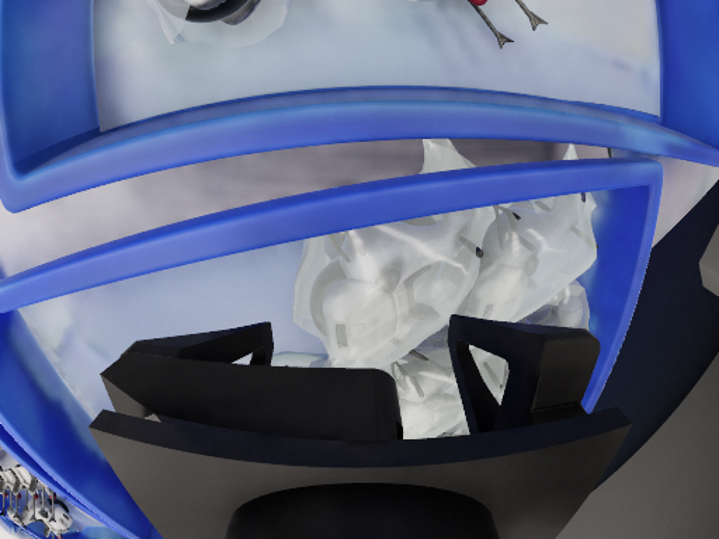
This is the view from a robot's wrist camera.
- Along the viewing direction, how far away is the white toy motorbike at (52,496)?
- About 0.211 m
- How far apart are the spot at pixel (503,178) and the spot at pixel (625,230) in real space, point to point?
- About 0.146 m
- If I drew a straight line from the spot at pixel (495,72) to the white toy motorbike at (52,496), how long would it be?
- About 0.610 m
